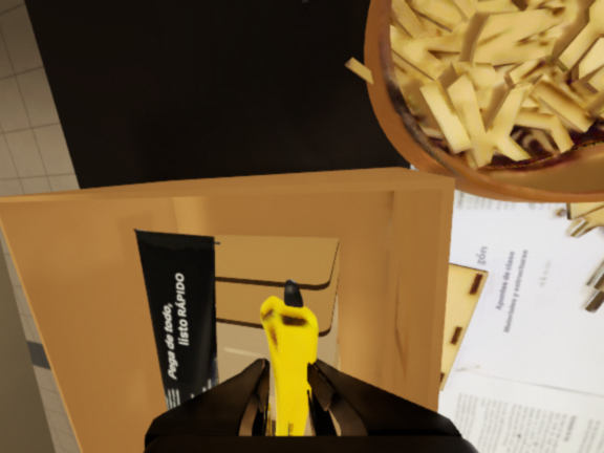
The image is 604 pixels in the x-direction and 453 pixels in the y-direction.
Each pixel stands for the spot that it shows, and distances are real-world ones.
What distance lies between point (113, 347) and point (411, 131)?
0.214 m

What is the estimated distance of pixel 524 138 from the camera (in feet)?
0.426

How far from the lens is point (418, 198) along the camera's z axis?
0.087 metres

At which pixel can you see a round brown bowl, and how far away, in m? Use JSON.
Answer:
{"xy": [417, 146], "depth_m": 0.118}

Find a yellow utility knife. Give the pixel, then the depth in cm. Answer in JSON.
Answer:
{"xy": [283, 331], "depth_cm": 10.5}

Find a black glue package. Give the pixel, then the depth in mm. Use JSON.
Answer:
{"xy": [173, 258], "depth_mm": 114}

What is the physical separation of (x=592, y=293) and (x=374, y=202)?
130 mm

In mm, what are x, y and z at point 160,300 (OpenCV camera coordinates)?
(-74, 39, 120)

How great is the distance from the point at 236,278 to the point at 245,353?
0.047 m

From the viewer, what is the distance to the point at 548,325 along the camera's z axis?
170mm

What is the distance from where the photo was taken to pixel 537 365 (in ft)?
0.586

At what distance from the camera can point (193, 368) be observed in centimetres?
12.2

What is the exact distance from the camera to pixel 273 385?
0.145 meters

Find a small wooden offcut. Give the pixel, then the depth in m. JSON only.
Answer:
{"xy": [469, 104], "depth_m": 0.118}

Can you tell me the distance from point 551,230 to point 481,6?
122 mm

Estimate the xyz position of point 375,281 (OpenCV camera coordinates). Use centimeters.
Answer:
(5.1, 4.0, 18.3)

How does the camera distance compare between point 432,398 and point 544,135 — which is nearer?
point 432,398

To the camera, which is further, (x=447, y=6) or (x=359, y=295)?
(x=359, y=295)

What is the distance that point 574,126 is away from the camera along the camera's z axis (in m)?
0.123

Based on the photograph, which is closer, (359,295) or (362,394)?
(362,394)

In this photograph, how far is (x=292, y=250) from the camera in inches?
6.31
